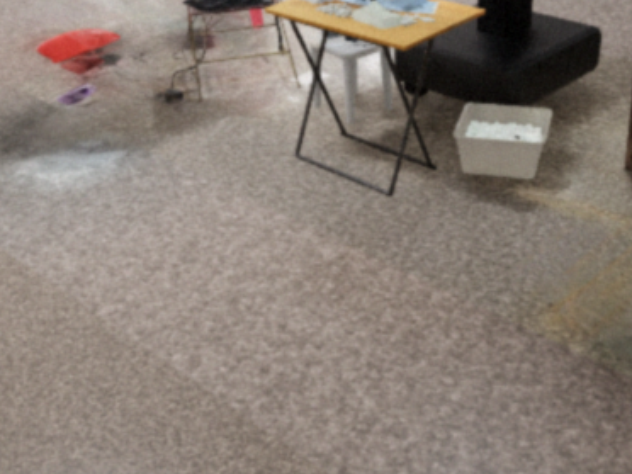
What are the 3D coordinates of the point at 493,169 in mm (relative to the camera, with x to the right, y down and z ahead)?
(592, -226, 3093)

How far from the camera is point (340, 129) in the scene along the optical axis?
11.163 feet

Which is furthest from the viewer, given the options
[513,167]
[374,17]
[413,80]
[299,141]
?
[413,80]

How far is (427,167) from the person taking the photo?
3.179 meters

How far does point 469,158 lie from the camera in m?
3.094

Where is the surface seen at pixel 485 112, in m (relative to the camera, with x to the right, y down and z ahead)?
(0.593, -0.435, 3.259)

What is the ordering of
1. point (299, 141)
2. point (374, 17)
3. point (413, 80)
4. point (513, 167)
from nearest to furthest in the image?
point (374, 17)
point (513, 167)
point (299, 141)
point (413, 80)

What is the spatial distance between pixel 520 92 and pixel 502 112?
0.344 ft

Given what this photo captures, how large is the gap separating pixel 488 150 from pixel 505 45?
0.577 m

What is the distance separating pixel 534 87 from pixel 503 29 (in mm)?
295

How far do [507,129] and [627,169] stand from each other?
1.390ft

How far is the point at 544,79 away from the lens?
3343 millimetres

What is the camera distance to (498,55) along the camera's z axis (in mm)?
3340

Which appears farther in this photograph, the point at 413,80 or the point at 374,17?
the point at 413,80

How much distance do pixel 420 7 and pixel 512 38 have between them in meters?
0.657

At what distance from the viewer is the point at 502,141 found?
3006 millimetres

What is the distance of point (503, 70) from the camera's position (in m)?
3.240

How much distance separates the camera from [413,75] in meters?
3.544

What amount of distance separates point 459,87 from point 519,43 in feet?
0.925

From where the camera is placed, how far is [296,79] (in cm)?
382.1

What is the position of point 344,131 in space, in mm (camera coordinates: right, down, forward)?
(103, -385, 3406)

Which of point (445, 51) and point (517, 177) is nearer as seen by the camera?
point (517, 177)

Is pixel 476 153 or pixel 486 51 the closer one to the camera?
pixel 476 153
